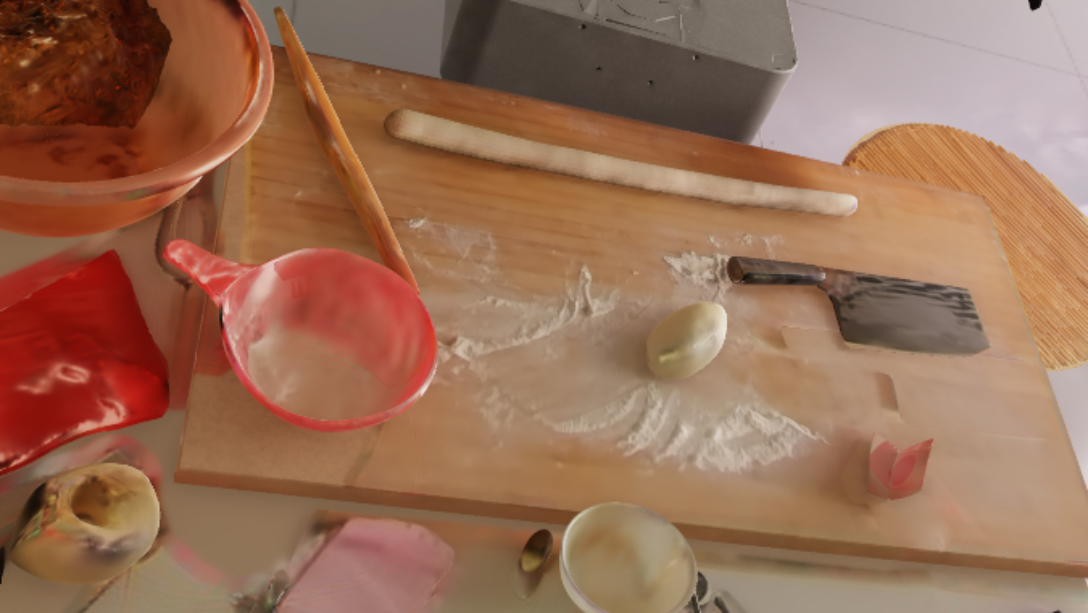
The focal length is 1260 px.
Operator: Give your best guess for how wide the pale oval dough ball is.
Robot: 5.6 cm.
Operator: How wide must the gripper open to fit around the small pastry at pixel (74, 537)?
Robot: 9.7 cm.
Operator: Say the depth of the long pale dough rope.
Robot: 121.4 cm.
